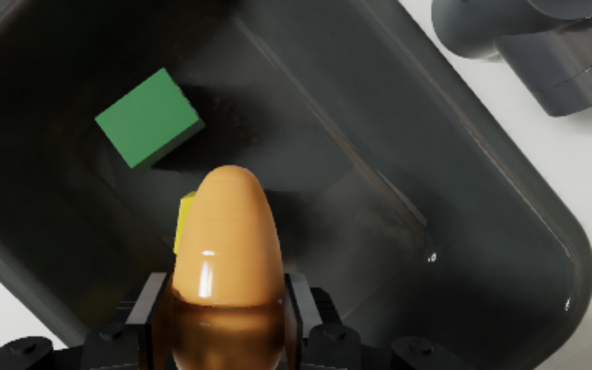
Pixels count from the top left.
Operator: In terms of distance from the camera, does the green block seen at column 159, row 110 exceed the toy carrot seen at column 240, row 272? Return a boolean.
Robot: True
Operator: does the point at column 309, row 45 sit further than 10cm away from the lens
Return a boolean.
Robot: True
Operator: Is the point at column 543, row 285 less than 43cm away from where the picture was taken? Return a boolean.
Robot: True
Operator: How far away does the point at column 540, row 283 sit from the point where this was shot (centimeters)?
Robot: Approximately 19.7cm
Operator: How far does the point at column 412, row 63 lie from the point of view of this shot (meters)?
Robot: Approximately 0.173m
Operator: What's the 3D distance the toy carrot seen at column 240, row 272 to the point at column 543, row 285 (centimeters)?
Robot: Approximately 13.7cm
